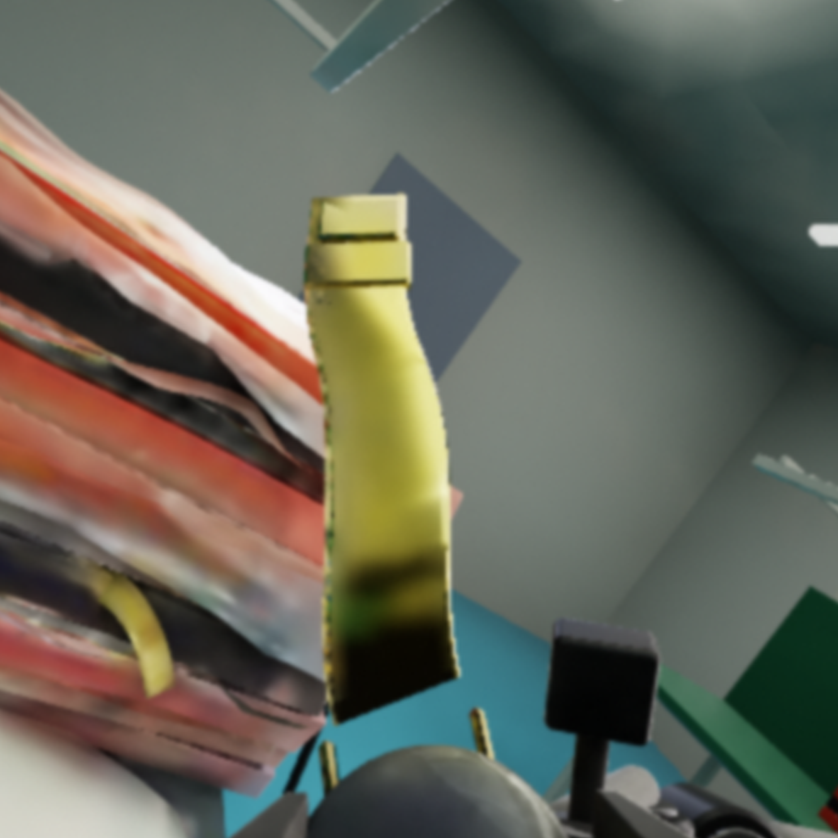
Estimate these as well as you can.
(1) Where's the yellow strap seen at (x=149, y=637) relative to the claw, left or right?
Solution: With respect to the fingers, the yellow strap seen at (x=149, y=637) is located on the left.
(2) How far in the gripper's pointing direction does the yellow strap seen at (x=149, y=637) lie beyond the fingertips?
Solution: The along-axis distance from the fingertips to the yellow strap seen at (x=149, y=637) works out to 0.302 metres.
(3) What's the along-axis gap between the gripper tips and the flat rectangular slab seen at (x=249, y=593)?
Solution: Along where the gripper points, the separation between its tips and the flat rectangular slab seen at (x=249, y=593) is 0.321 metres.
(4) My fingers vs the flat rectangular slab seen at (x=249, y=593): how far apart, left to right?
Solution: The lateral offset of the flat rectangular slab seen at (x=249, y=593) from the gripper fingertips is 0.108 metres to the left.
